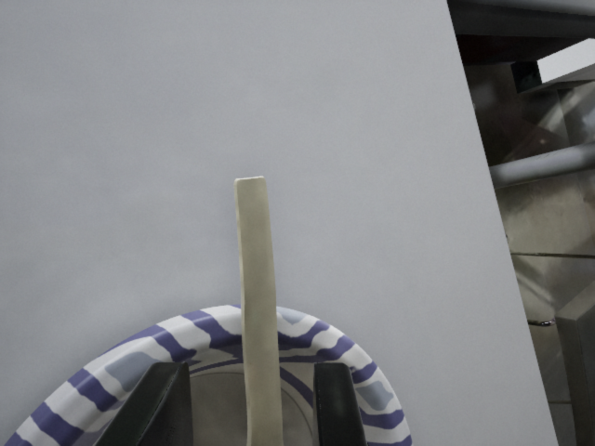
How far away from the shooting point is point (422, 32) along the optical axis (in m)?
0.25

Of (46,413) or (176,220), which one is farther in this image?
(176,220)

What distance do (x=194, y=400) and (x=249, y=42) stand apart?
15.0 cm

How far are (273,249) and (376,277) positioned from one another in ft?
0.20

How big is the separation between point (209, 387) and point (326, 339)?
49mm

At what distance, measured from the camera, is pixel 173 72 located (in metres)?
0.16

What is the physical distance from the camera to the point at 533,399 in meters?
0.27

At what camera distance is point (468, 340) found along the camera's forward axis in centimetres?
24.3

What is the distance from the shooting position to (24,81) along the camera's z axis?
134 millimetres

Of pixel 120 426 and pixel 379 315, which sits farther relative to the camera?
pixel 379 315

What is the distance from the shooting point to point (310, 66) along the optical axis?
201 millimetres

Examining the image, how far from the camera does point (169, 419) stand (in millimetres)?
67

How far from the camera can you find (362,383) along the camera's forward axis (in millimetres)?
150

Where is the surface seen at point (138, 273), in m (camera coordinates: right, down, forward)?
(-0.056, 0.018, 0.146)

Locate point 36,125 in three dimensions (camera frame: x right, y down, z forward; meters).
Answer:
(-0.085, -0.032, 0.135)

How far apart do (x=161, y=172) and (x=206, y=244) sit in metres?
0.03

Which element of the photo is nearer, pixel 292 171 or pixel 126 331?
pixel 126 331

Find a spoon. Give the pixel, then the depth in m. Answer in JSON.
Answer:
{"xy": [257, 343], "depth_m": 0.125}
